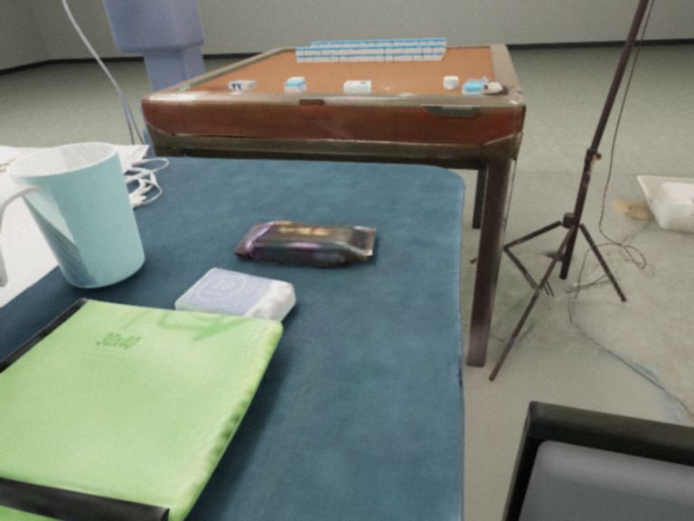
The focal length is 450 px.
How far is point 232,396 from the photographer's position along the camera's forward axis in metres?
0.237

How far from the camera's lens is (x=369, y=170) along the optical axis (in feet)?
1.901

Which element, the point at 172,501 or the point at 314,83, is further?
the point at 314,83

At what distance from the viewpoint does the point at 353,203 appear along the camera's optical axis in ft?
1.628

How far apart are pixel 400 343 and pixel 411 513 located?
11.3 centimetres

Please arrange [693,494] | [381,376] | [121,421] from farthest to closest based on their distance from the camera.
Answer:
[693,494] → [381,376] → [121,421]

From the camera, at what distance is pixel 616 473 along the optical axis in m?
0.315

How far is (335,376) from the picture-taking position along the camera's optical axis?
278 millimetres

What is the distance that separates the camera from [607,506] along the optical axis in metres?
0.327

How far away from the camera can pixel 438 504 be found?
0.681ft

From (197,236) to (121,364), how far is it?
0.206m

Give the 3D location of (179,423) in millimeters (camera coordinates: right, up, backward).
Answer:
(-83, -81, -222)

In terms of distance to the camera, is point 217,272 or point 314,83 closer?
point 217,272

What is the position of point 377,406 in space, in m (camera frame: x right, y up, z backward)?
(0.017, -0.084, -0.257)

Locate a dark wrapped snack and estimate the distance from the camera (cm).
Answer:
[296, 236], 39.9 cm

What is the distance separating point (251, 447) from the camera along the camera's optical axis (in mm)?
239

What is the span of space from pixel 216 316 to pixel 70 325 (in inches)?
3.75

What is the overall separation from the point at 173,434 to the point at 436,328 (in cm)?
17.8

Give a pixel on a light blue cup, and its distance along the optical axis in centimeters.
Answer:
[93, 182], 33.4 centimeters
